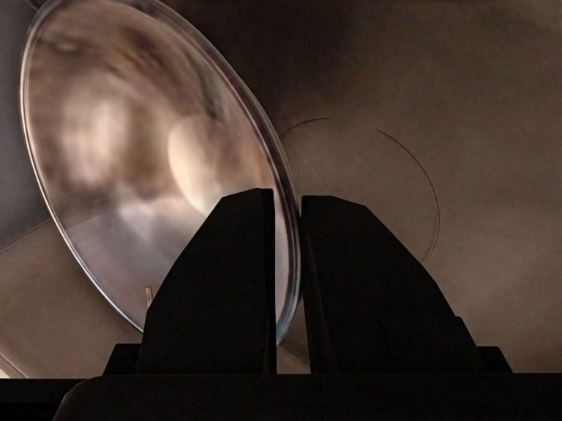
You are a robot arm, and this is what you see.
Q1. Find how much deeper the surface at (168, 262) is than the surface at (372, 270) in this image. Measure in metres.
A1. 0.082 m

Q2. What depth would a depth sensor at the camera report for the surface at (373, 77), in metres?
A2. 0.106 m

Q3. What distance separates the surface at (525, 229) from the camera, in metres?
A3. 0.104 m

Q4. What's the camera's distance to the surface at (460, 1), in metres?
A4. 0.089 m

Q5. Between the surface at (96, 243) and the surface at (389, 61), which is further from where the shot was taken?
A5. the surface at (96, 243)

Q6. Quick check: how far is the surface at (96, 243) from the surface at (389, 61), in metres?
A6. 0.107 m

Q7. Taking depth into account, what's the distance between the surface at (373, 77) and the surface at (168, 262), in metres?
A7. 0.087 m

